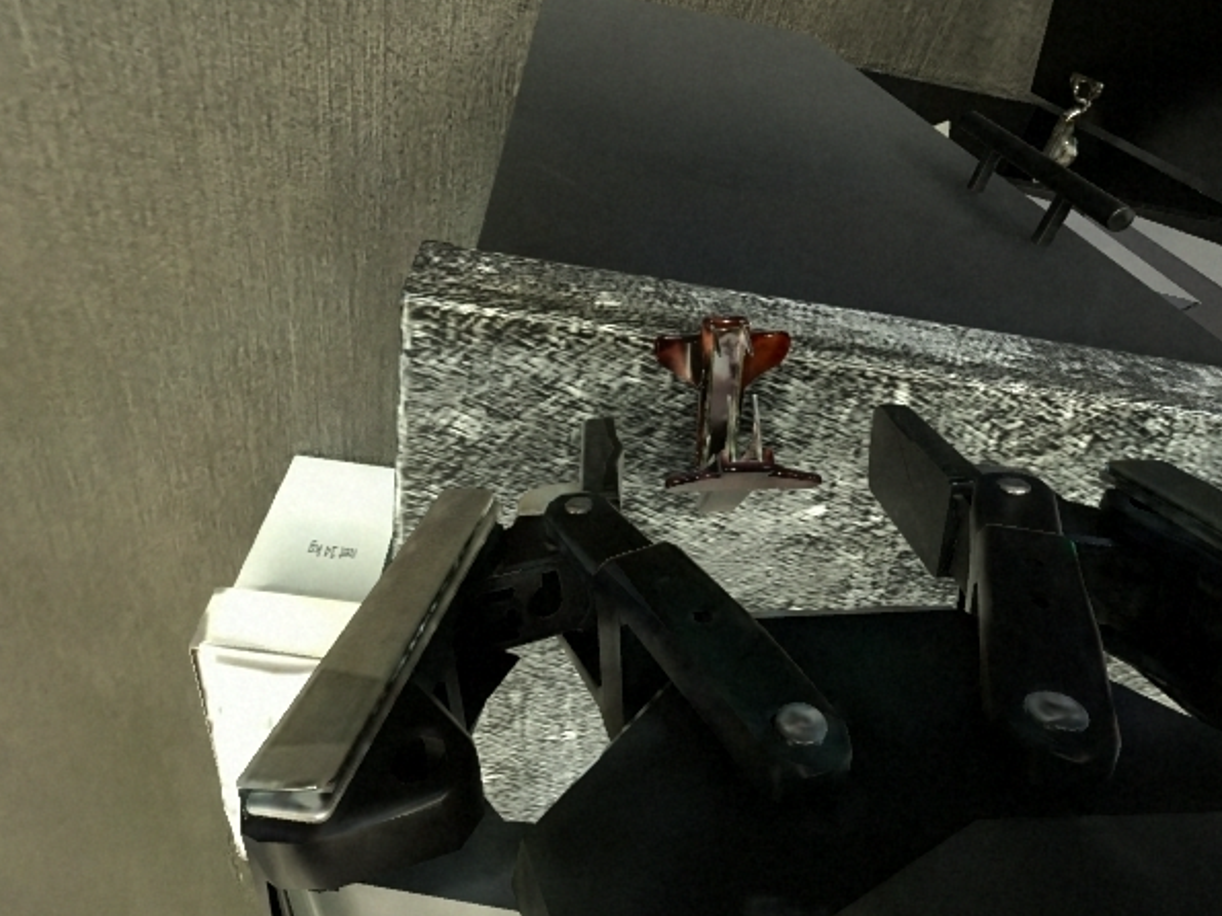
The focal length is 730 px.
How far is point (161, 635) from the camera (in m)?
1.626
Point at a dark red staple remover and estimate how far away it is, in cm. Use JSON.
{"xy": [721, 391], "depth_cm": 20.2}
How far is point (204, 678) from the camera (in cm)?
102.0
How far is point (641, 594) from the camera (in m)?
0.094
